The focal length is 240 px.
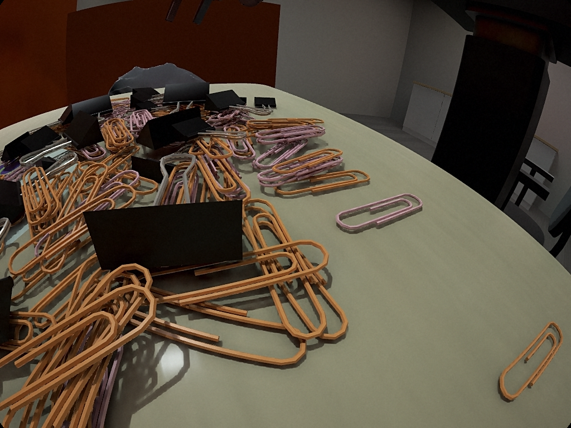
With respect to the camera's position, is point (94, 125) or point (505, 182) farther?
point (505, 182)

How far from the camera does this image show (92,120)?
0.09 metres

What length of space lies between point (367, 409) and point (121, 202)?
91 mm

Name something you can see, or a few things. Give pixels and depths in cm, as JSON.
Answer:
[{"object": "black binder clip", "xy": [80, 126], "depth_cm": 9.3}, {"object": "orange paper clip", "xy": [279, 307], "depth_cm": 4.6}, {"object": "pink paper clip", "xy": [290, 134], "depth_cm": 11.7}]

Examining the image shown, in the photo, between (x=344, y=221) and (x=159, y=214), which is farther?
(x=344, y=221)

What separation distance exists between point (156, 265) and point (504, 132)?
0.41m

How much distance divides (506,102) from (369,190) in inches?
13.17

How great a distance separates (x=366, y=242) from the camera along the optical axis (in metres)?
0.07

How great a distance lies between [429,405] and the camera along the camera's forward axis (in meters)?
0.03

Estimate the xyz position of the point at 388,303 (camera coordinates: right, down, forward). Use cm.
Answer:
(2.5, 2.2, 5.3)

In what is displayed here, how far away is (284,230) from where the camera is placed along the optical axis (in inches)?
2.56

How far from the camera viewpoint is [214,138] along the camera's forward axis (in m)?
0.10

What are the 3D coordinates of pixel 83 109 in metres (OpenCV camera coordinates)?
(-0.149, -0.077, 0.125)

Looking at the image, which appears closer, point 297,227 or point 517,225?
point 297,227

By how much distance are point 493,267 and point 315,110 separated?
0.20 m

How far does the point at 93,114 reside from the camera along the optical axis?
5.05 inches

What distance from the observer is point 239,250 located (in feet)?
0.17

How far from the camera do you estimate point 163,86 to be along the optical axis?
71.2 centimetres
